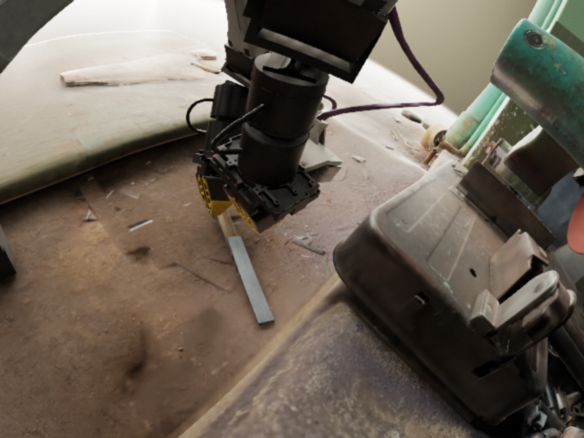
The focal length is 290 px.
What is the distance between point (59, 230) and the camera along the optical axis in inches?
13.68

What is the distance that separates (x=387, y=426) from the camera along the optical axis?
0.192 m

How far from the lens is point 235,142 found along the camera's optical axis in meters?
0.291

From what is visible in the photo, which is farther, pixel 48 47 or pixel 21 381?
pixel 48 47

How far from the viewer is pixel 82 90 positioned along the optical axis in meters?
0.531

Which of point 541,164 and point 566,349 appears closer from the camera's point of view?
point 566,349

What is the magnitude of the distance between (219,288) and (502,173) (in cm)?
54.9

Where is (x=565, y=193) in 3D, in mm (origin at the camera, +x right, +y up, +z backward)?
(786, 72, -588)

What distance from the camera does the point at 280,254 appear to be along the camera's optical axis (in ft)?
1.587

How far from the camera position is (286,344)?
0.246m

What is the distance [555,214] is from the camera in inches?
24.66

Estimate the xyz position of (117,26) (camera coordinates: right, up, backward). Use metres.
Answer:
(-0.927, 1.018, -1.137)

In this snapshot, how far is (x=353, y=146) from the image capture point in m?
0.897

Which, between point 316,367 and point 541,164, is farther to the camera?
point 541,164

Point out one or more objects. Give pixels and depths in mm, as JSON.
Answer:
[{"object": "long thin brown bar", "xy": [228, 222], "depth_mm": 487}, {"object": "chop saw", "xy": [464, 337], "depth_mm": 211}, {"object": "grey metal strip", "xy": [252, 279], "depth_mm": 419}]

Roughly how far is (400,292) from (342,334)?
6.3 centimetres

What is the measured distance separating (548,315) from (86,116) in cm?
73.2

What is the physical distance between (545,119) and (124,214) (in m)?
0.620
